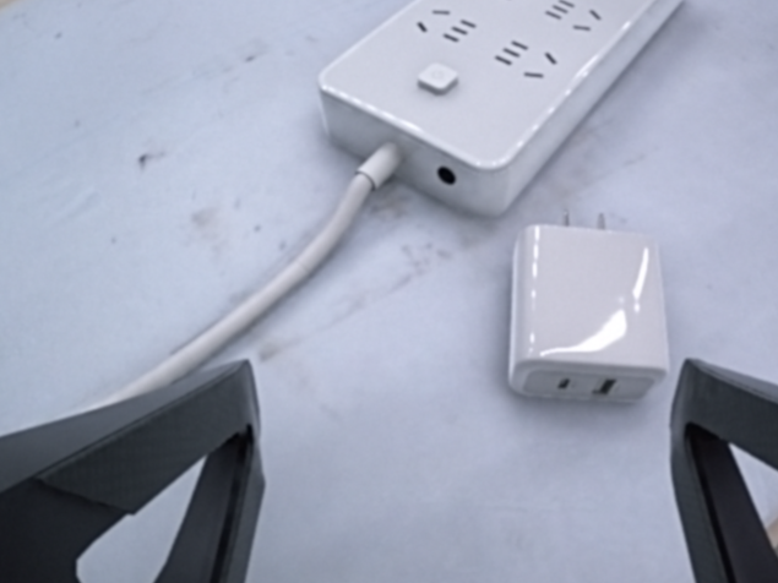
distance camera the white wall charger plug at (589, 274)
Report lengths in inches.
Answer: around 7.2 inches
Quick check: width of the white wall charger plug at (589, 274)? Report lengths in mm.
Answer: around 47 millimetres
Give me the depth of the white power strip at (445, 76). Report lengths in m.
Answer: around 0.216 metres
